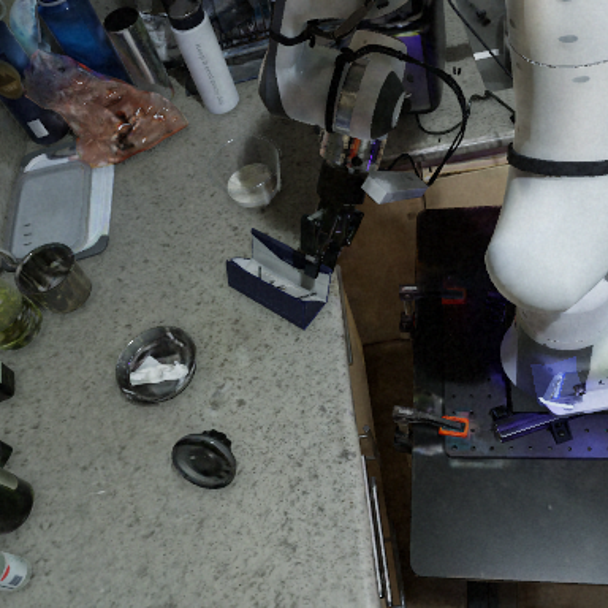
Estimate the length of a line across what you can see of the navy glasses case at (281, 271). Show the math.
Actual size ≈ 10.6 cm
Endpoints: (262, 305), (295, 250)
Size in the image = √((295 - 262)² + (305 - 250)²) = 64 px
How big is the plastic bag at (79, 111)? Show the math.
Actual size ≈ 27.1 cm
Endpoints: (22, 87), (158, 144)
Size in the image = √((158 - 22)² + (144 - 87)²) = 147 px
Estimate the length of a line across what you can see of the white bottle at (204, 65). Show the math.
Actual size ≈ 7.1 cm
Endpoints: (190, 71), (224, 58)
Size in the image = √((224 - 190)² + (71 - 58)²) = 36 px
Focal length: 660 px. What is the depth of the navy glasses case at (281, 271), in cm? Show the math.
Depth = focal length × actual size / size in the image = 660 × 10.6 / 64 = 109.3 cm
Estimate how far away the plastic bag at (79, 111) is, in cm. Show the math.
Depth = focal length × actual size / size in the image = 660 × 27.1 / 147 = 121.7 cm
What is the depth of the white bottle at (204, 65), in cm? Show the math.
Depth = focal length × actual size / size in the image = 660 × 7.1 / 36 = 130.2 cm
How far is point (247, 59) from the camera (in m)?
1.41
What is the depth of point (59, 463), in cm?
100.2
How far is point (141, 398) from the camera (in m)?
1.03
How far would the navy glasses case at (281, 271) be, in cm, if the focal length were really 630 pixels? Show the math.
Depth = focal length × actual size / size in the image = 630 × 10.6 / 64 = 104.3 cm
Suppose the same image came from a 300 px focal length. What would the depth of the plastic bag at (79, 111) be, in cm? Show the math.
Depth = focal length × actual size / size in the image = 300 × 27.1 / 147 = 55.3 cm
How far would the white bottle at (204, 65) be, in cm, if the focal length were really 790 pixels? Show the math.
Depth = focal length × actual size / size in the image = 790 × 7.1 / 36 = 155.8 cm
